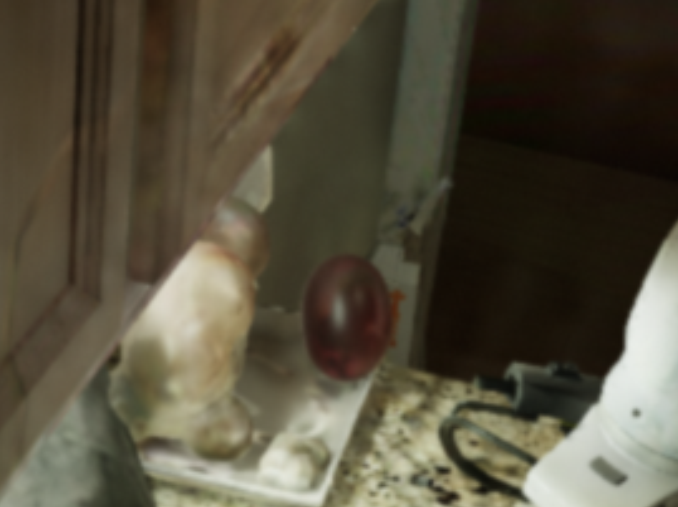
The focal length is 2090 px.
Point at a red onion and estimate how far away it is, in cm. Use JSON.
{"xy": [356, 334], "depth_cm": 174.3}
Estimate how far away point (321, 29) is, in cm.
111.1
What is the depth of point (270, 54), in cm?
104.7
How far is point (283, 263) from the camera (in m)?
2.666
